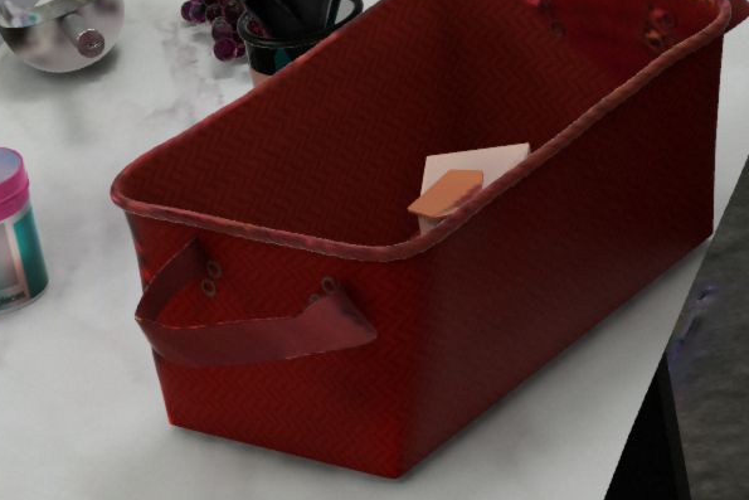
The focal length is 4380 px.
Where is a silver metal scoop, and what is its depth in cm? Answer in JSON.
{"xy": [72, 35], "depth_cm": 315.9}
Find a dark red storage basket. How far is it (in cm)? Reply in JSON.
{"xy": [267, 297], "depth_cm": 261.8}
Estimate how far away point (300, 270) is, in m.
2.583
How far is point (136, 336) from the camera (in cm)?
288.0
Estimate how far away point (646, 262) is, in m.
2.764
